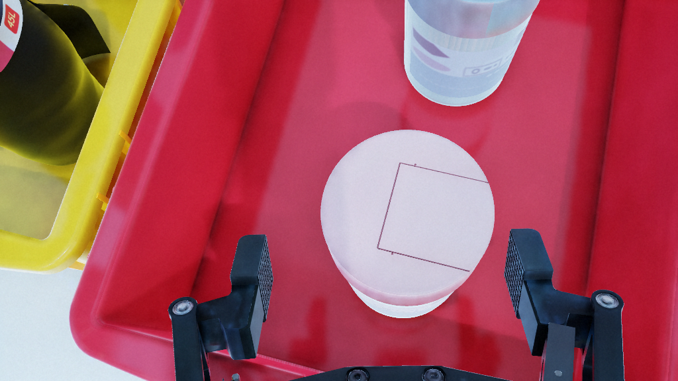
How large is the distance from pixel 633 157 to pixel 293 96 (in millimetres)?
145

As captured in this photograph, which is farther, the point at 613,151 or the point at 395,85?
the point at 395,85

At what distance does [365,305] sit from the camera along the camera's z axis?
0.24m

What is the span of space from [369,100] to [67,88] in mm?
126

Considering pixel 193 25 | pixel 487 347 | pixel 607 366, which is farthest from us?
pixel 487 347

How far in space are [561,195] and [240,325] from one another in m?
0.16

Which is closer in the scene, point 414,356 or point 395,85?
point 414,356

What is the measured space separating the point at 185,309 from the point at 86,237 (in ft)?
0.20

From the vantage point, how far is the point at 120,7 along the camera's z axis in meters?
0.29

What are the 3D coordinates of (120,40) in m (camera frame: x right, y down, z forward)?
(-0.108, -0.074, 0.288)

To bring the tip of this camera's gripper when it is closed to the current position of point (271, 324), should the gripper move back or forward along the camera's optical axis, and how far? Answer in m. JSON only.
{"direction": "forward", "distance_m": 0.067}

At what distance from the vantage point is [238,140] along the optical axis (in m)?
0.27

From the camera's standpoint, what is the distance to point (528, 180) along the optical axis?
0.817 feet

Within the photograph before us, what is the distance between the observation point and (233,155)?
262 mm

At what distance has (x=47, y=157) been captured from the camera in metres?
0.25

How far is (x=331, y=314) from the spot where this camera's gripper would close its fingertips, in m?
0.07

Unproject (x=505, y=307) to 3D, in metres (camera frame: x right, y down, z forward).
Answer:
(0.067, 0.047, 0.234)

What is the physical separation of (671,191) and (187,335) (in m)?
0.15

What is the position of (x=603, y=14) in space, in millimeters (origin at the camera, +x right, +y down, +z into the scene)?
(122, -82, 269)

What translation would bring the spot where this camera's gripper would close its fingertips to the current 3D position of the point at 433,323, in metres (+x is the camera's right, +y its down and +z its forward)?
(0.024, 0.033, 0.062)

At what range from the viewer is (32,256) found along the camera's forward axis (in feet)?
0.61

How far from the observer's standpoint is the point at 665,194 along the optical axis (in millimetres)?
186

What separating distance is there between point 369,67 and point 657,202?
0.446 ft

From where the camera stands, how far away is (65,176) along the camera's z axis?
0.27 metres

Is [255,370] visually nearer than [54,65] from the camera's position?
Yes

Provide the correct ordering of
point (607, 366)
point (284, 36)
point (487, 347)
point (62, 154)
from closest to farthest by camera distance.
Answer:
point (607, 366), point (487, 347), point (62, 154), point (284, 36)

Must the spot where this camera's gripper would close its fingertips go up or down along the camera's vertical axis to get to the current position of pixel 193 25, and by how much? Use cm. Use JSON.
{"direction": "up", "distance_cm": 7.9}
